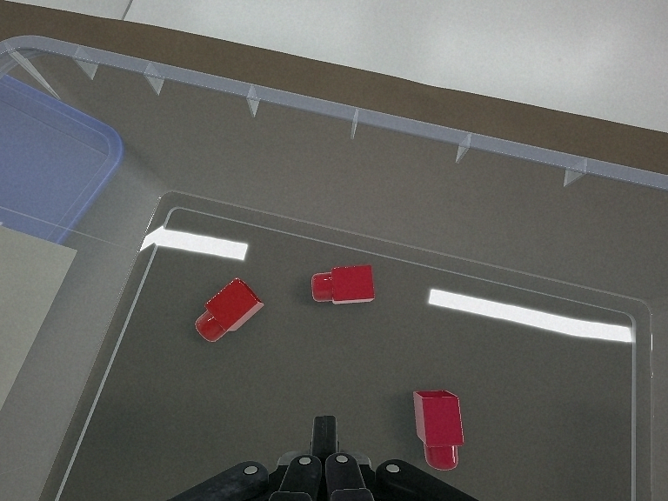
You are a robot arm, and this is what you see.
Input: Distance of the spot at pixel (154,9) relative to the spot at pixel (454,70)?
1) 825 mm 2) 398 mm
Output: 2
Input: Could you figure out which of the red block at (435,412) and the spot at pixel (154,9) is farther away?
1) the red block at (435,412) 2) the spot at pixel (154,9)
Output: 2
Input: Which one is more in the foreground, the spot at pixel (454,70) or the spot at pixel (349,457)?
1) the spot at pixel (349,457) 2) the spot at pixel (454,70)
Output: 1
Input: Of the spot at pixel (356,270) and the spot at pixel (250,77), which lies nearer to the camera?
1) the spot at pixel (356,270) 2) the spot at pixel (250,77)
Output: 1
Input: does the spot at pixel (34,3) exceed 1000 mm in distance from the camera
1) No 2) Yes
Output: 1
